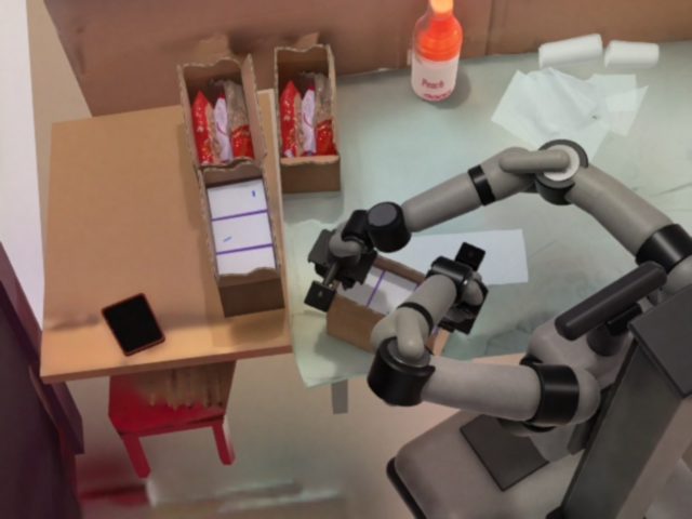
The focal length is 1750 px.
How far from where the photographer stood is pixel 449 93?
3.265m

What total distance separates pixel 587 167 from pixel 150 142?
899 millimetres

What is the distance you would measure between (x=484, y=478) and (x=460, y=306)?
2.265 ft

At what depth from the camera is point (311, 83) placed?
318.0cm

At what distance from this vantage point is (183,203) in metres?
3.152

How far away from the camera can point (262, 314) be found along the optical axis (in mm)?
3067

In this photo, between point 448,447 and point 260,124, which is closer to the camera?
point 260,124

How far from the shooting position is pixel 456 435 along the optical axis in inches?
132.12

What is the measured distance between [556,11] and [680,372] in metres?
1.057

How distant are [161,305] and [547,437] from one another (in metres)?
0.717

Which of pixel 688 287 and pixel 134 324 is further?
pixel 134 324

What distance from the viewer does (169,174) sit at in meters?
3.175

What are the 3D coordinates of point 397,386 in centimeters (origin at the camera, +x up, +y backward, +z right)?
(-17.7, -243.4, 7.2)

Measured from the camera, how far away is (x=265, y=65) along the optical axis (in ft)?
10.507

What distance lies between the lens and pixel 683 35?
330.6 cm

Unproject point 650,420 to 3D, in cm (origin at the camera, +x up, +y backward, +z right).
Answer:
(-22.8, -248.6, 43.3)

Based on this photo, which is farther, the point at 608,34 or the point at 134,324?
the point at 608,34

